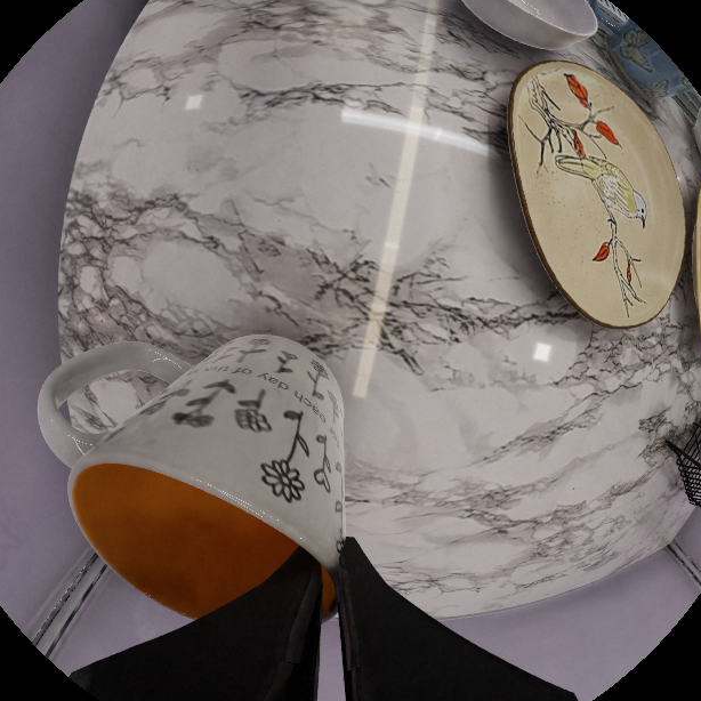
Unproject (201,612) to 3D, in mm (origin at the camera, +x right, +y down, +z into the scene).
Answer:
(-56, 100, 72)

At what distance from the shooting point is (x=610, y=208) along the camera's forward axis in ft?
0.46

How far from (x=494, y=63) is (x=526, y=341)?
0.660 feet

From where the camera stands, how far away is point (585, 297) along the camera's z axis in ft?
0.48

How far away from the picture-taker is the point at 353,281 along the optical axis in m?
0.17

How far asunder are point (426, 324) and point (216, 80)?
21.7 cm

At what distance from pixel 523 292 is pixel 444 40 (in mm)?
187

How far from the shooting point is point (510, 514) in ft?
0.71

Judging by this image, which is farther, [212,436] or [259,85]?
[259,85]

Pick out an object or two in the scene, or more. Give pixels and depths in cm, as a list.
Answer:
- white mug (169, 480): 11.3 cm
- beige plate (614, 240): 14.4 cm

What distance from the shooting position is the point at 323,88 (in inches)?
5.19

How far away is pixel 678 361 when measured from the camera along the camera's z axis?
0.18 meters

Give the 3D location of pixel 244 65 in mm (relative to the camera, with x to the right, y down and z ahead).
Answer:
(-69, -189, 124)

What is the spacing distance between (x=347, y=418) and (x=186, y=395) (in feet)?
0.40

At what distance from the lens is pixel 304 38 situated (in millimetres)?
119

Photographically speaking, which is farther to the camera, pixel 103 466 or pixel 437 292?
pixel 437 292

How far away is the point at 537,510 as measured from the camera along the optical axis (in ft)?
0.71

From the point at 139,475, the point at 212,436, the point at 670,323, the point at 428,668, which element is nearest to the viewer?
the point at 428,668
